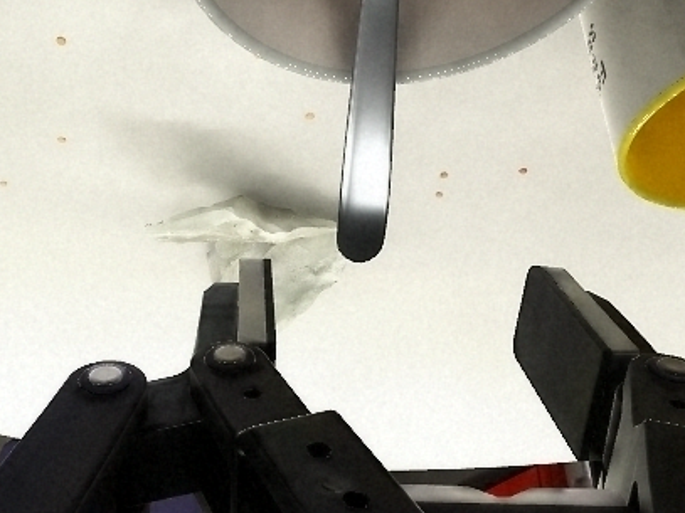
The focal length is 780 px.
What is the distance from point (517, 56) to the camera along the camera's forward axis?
330 mm

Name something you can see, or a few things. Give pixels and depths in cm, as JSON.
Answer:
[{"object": "silver spoon", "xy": [377, 29], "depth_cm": 17.3}]

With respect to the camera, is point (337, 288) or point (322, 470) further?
point (337, 288)

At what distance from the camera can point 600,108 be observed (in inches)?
14.40

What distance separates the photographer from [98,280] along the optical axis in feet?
1.617

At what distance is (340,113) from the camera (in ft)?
1.164

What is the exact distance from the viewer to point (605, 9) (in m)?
0.227

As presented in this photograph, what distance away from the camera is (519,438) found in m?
0.904

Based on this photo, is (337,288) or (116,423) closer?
(116,423)

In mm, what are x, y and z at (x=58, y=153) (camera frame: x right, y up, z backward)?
(-138, 50, -367)

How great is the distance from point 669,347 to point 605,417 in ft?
1.827

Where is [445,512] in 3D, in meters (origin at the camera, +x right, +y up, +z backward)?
(0.012, -0.030, -0.095)

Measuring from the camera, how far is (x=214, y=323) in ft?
0.457

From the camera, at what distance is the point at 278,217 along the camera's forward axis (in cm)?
41.2

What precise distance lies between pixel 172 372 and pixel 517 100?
1.359ft

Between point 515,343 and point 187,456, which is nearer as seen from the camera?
point 187,456

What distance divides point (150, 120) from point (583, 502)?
290 millimetres

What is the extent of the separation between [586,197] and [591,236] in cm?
4.7
